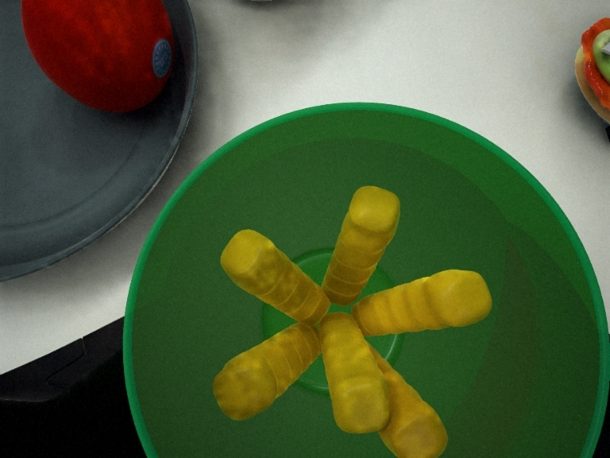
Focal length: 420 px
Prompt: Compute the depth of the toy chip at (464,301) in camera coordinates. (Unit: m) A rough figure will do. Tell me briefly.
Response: Roughly 0.09 m from the viewpoint.

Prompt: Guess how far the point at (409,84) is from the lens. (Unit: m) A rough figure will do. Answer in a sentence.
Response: I'd say 0.28 m.

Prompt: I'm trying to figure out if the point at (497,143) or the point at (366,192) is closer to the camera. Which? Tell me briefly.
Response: Looks like the point at (366,192).

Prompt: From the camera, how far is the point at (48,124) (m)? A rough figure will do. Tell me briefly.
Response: Looks like 0.27 m.

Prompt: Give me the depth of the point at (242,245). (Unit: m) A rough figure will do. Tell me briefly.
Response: Depth: 0.10 m.

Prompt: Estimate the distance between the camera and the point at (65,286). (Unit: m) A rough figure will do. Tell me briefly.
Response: 0.25 m.

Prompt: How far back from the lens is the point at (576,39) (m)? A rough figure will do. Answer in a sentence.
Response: I'd say 0.28 m.

